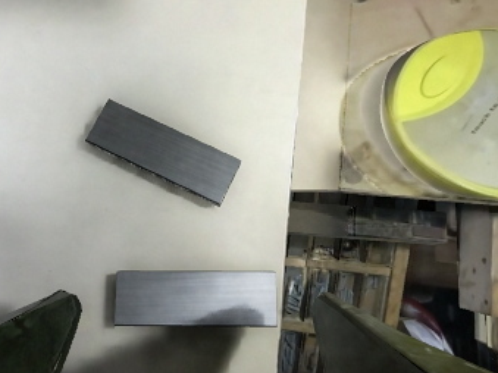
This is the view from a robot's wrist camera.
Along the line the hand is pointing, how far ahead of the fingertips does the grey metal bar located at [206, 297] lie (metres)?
0.013
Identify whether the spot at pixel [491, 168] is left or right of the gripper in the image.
right
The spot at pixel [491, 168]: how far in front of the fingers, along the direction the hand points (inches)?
5.3
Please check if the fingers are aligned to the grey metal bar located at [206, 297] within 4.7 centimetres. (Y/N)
Y
